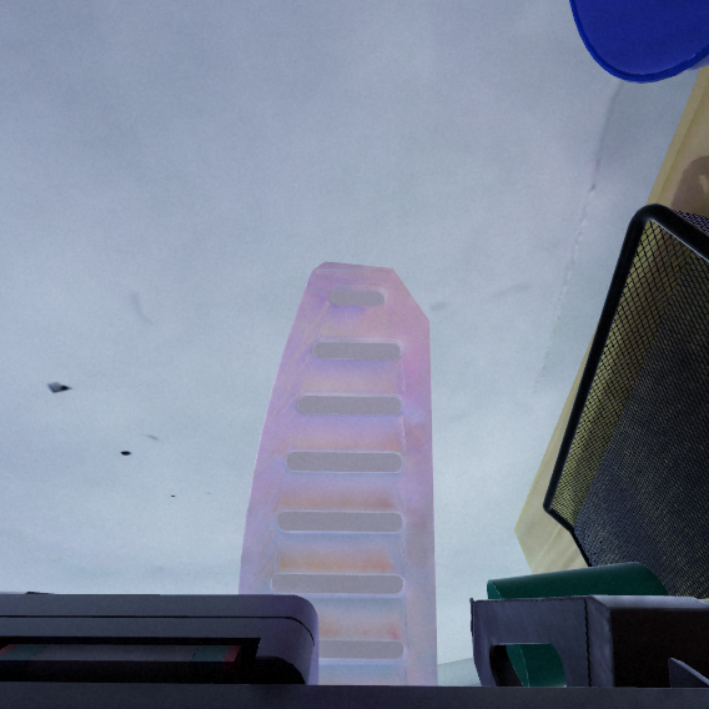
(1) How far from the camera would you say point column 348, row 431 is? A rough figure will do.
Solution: Approximately 0.14 m.
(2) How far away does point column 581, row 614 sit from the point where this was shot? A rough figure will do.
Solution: The camera is 0.08 m from point column 581, row 614.
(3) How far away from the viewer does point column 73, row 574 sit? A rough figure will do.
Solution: Somewhere near 0.55 m.
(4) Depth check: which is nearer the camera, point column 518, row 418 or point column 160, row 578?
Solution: Point column 518, row 418 is in front.
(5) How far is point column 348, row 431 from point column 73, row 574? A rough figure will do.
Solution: 0.59 m or so.
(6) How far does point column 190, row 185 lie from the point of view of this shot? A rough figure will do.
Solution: I'd say 0.22 m.
